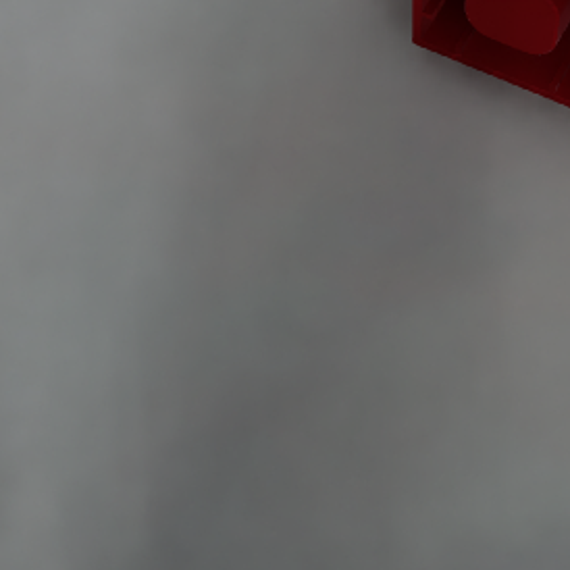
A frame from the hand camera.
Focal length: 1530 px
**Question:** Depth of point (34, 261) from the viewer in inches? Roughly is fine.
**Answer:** 9 inches.

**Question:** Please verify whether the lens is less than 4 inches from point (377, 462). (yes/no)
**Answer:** No.

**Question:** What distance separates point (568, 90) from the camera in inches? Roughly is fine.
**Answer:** 9 inches.

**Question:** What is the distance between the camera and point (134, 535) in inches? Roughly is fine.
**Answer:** 8 inches.

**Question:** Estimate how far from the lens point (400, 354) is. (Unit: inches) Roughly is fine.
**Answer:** 8 inches.

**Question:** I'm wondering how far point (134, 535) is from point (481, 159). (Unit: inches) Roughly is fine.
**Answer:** 3 inches.

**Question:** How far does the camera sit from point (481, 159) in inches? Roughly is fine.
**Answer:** 9 inches.

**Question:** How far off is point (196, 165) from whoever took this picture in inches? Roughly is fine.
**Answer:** 9 inches.

